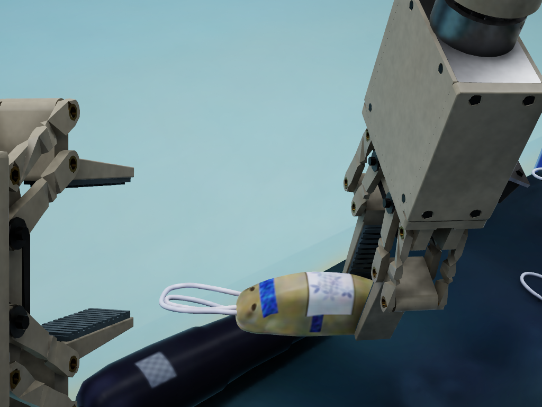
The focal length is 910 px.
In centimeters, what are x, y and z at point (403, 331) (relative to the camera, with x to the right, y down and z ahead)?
(9.7, 9.4, 67.1)

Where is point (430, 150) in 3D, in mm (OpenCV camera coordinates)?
(66, -22, 375)

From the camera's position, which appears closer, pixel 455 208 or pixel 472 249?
pixel 455 208

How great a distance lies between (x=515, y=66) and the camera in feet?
1.202

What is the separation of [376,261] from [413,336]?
23.0 cm

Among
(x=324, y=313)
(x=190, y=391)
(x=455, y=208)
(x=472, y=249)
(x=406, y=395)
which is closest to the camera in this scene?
(x=455, y=208)

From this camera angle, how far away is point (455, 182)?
15.25 inches

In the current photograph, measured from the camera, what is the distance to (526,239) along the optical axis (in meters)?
0.787

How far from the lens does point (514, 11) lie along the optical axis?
1.144 feet

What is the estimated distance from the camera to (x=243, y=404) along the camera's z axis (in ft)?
1.957

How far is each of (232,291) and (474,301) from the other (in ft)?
0.856

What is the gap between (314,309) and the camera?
19.42 inches

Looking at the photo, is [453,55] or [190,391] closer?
[453,55]

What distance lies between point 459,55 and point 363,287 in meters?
0.172

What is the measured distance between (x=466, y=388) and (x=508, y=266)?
16.0cm

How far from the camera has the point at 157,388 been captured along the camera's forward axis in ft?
1.795

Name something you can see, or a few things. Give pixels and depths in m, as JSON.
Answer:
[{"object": "yellow oblong block", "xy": [305, 306], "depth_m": 0.491}]

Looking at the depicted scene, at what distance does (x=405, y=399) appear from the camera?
0.610 metres
